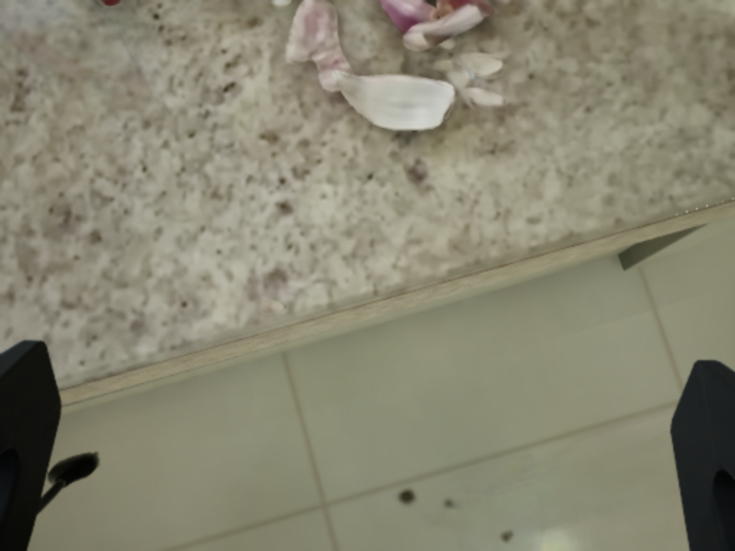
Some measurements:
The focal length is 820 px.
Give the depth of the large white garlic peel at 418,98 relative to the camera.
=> 26.2 cm
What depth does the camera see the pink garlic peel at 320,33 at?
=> 27.0 cm
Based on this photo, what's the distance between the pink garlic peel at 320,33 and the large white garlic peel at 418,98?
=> 4.0 cm
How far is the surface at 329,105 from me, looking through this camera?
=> 26.9 cm
